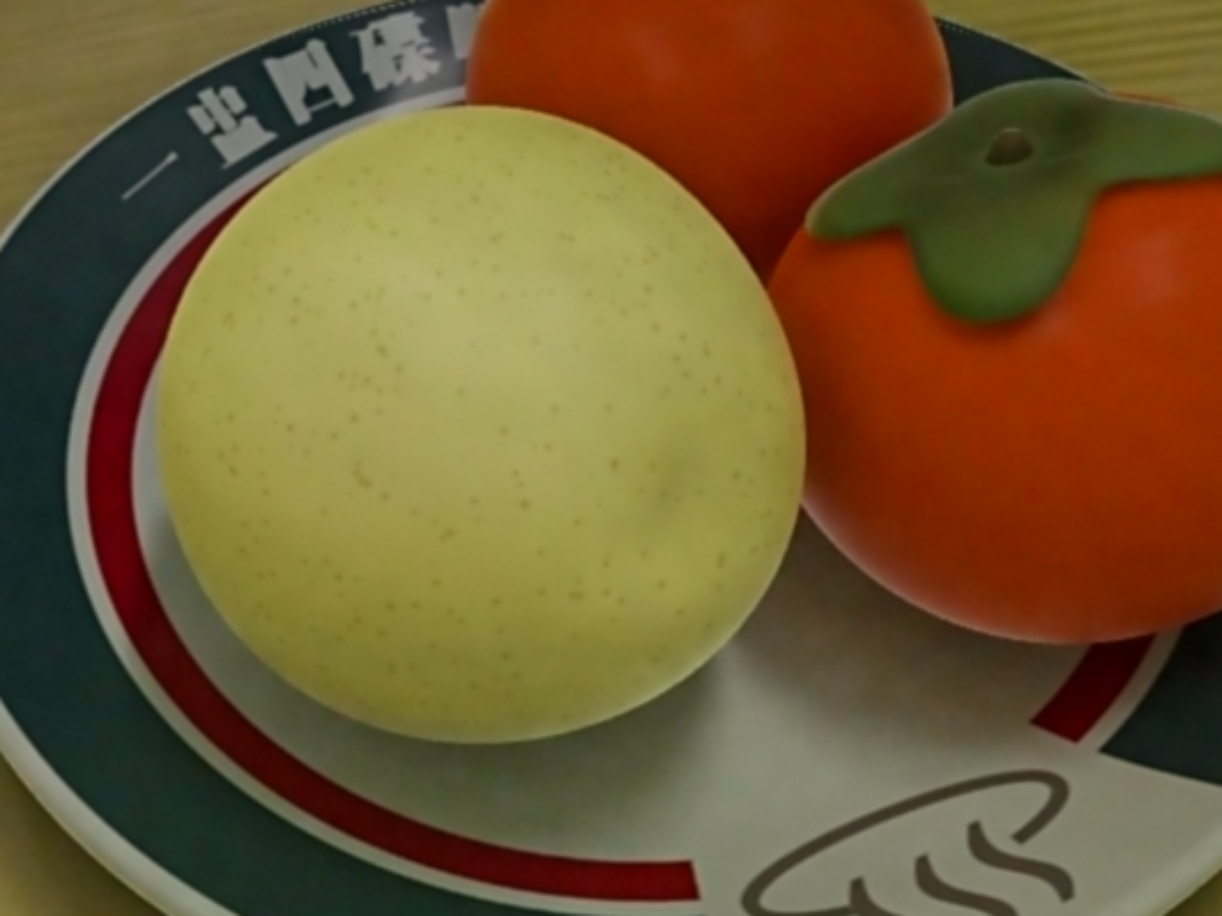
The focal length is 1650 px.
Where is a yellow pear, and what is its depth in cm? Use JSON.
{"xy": [419, 449], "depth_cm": 16.1}
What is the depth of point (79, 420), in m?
0.245
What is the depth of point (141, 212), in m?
0.275
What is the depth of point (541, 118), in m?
0.189
